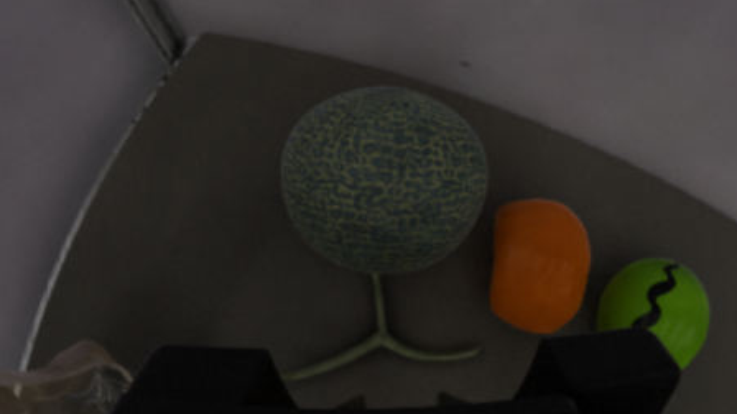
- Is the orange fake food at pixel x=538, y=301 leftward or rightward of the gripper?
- Right for the orange fake food at pixel x=538, y=301.
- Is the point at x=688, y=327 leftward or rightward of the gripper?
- Right for the point at x=688, y=327.
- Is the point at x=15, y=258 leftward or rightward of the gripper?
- Left for the point at x=15, y=258.
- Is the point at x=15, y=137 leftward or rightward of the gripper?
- Left for the point at x=15, y=137.
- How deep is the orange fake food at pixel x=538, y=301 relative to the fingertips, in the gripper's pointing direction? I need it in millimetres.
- The orange fake food at pixel x=538, y=301: 71 mm.
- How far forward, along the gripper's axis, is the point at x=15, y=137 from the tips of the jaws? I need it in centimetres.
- Around 16.1 cm to go.
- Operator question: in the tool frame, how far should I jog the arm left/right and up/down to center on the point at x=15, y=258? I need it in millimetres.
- The gripper should go 395 mm left and 13 mm down.
